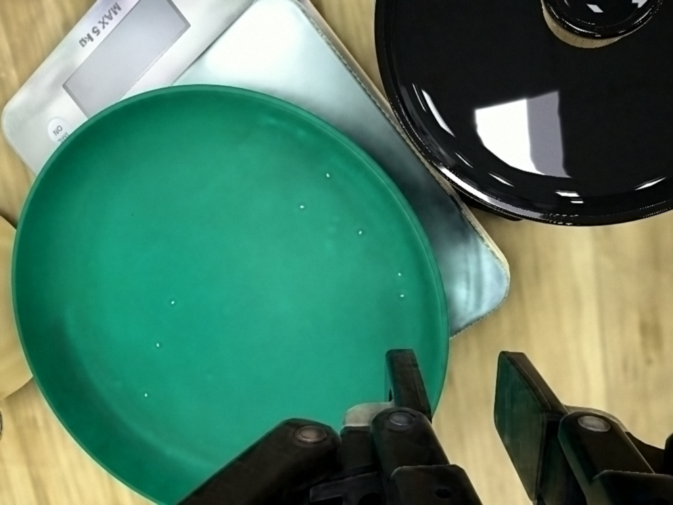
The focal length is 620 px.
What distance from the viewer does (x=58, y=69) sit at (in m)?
0.27

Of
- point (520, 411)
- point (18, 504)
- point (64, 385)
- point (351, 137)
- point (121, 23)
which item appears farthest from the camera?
point (18, 504)

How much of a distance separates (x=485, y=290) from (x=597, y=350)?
0.06 metres

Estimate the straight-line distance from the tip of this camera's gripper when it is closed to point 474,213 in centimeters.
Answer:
10.7

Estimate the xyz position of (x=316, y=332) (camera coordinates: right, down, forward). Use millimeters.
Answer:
(-8, 33, 257)

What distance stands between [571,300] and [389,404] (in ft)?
0.48

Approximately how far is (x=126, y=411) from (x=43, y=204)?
102mm

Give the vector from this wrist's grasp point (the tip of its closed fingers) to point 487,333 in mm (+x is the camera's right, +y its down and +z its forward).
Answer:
(34, 0, 101)

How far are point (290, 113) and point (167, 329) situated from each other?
11.5cm

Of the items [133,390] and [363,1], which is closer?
[363,1]

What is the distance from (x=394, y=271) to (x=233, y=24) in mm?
114

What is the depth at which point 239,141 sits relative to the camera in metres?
0.24

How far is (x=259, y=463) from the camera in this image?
0.345 feet

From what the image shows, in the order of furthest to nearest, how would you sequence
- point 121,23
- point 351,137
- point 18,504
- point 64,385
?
point 18,504 → point 64,385 → point 121,23 → point 351,137

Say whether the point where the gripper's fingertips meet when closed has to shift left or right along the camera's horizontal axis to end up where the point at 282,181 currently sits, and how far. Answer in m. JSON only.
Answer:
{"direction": "left", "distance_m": 0.054}

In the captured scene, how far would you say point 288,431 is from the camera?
116 mm

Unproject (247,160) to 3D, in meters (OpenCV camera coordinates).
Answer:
(-0.036, -0.037, 0.246)

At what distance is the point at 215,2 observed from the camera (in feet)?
0.81

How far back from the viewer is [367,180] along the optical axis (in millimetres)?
231

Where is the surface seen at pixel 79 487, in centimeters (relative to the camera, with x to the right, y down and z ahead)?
(-14.4, 13.2, 34.5)

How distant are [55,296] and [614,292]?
0.792 feet

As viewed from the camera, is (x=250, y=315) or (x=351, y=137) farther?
(x=250, y=315)

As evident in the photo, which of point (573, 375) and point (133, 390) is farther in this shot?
point (133, 390)

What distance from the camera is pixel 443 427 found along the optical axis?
284mm

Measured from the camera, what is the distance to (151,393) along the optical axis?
284 mm

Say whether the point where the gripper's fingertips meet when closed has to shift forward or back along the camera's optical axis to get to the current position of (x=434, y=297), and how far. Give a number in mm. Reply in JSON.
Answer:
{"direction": "forward", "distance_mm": 62}

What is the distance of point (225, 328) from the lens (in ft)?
0.88
